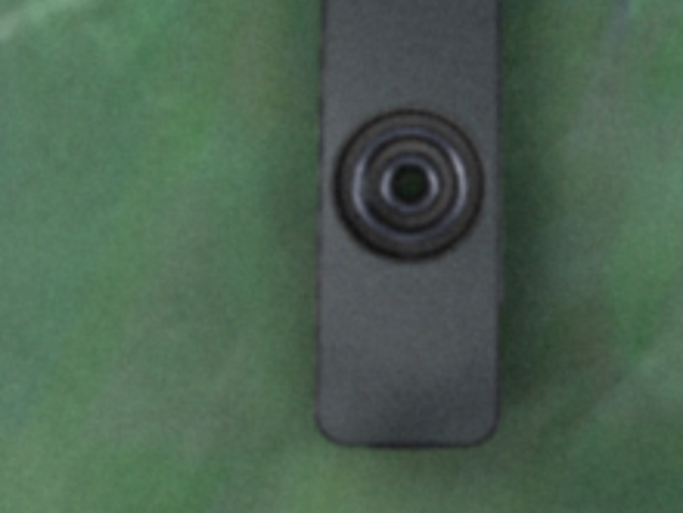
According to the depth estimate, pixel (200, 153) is 6.9 inches from the camera.
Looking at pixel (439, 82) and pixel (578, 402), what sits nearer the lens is pixel (439, 82).
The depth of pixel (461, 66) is 5.5 inches.
